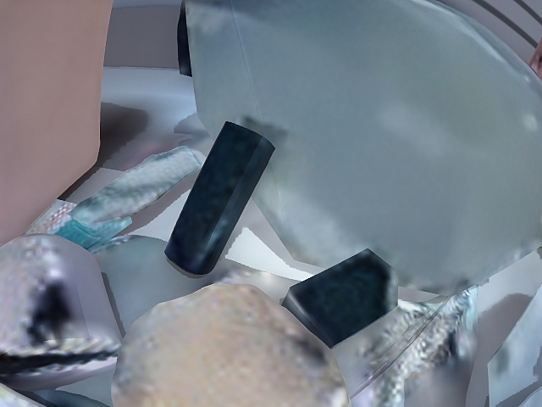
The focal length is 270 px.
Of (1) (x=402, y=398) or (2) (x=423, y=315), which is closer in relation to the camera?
(1) (x=402, y=398)

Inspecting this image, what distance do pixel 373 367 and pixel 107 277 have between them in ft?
0.314

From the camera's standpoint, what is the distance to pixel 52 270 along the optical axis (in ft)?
0.159

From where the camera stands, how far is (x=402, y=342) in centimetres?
8.0

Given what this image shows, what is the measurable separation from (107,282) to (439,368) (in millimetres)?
125

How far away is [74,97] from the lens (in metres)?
0.091

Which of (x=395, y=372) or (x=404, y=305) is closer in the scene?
(x=395, y=372)

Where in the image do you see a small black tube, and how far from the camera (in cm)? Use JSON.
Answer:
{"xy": [213, 196], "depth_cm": 8.5}

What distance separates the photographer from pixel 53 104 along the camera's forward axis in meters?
0.080

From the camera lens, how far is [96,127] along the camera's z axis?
0.115 metres

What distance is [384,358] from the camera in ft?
0.244

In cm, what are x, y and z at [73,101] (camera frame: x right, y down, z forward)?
(-8.9, -4.6, 9.1)

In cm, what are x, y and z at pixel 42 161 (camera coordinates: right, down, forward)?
(-10.1, -1.8, 8.6)

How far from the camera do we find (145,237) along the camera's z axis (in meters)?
0.101

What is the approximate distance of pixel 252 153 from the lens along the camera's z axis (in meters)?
0.084

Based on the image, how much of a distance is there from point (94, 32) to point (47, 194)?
0.254 ft

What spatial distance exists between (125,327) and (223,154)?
0.211 ft
